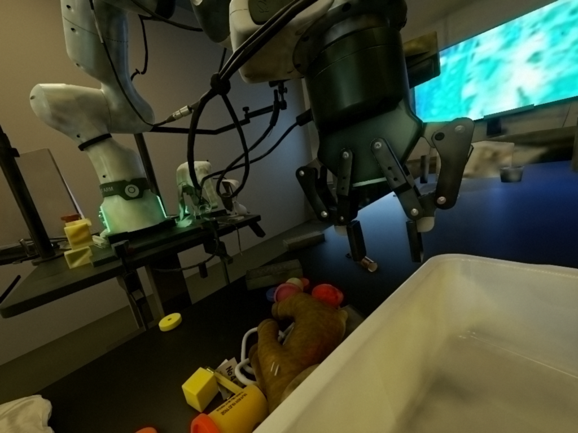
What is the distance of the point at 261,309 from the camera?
1.285 feet

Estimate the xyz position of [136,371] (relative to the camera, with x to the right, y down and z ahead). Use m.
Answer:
(-0.215, 0.219, 0.300)

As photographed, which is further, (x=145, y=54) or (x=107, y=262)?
(x=145, y=54)

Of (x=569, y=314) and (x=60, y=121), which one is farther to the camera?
(x=60, y=121)

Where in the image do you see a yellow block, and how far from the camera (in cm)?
(197, 384), 23.5 cm

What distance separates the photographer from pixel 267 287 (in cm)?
46.1

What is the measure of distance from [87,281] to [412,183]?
0.574 metres

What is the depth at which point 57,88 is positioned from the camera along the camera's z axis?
19.34 inches

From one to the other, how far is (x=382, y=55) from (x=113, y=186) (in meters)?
0.684

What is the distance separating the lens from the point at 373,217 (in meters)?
0.845

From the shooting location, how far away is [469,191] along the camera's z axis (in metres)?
0.995

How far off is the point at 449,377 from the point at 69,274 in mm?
679

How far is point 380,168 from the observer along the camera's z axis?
163 millimetres

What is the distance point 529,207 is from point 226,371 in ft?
3.118

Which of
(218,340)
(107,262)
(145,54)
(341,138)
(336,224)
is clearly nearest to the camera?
(341,138)

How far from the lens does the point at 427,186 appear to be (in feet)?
3.998

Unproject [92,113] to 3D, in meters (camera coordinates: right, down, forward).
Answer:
(-0.490, -0.258, 0.530)

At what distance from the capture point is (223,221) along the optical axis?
758mm
